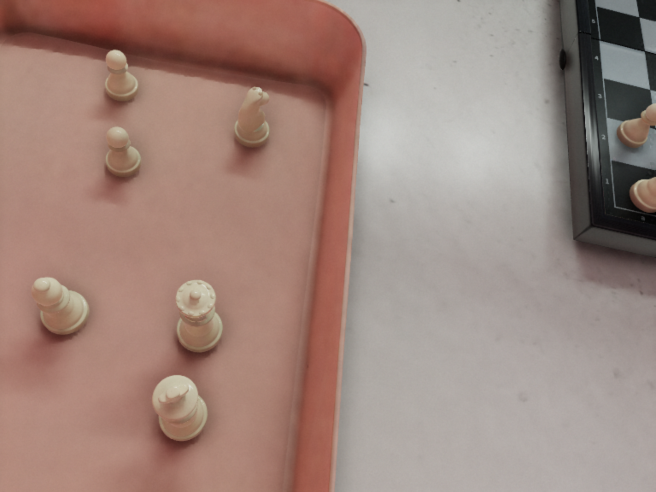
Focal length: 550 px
How far back from the white chess bishop at 53,304 is the surface at 137,253 along the optical axis (metres)? Just the number.
Answer:
0.036
What distance is the white pawn at 119,144 from the camera at (metres)? Just the number.
Answer:
0.231
Say the depth of the surface at 386,46. Use metres. Just the number.
Answer:
0.313
Determine the distance from the surface at 547,272 to the surface at 21,473. Use metres. Just the number.
Answer:
0.235
Checking: how far is the surface at 159,102 from my camera right now (metres)? Just the number.
Answer:
0.268
